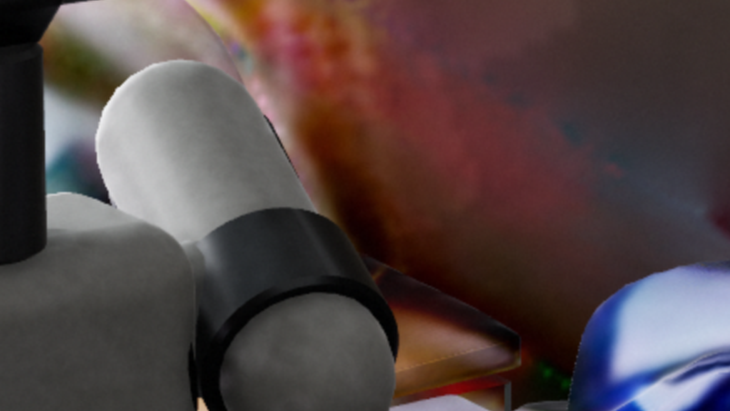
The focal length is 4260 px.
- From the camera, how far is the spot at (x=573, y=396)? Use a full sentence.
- The distance between the lens and the spot at (x=573, y=396) is 3.30 m.
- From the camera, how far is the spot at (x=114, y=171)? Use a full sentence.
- The distance between the lens and the spot at (x=114, y=171) is 2.05 m.
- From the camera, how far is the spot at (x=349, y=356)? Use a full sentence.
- The distance between the lens and the spot at (x=349, y=356) is 1.92 m.
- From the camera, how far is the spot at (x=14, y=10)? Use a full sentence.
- The distance between the lens and the spot at (x=14, y=10) is 1.85 m.
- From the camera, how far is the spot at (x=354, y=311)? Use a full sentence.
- The distance between the lens and the spot at (x=354, y=311) is 1.93 m.
